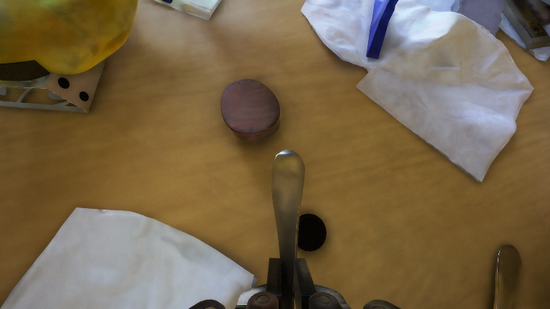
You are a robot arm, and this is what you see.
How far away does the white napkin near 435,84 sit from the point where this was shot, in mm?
228 mm
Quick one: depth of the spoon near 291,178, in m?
0.128 m
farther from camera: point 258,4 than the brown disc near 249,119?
Yes
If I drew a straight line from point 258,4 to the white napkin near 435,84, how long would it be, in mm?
243 mm
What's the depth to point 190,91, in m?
0.207 m
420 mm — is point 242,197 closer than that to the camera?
Yes
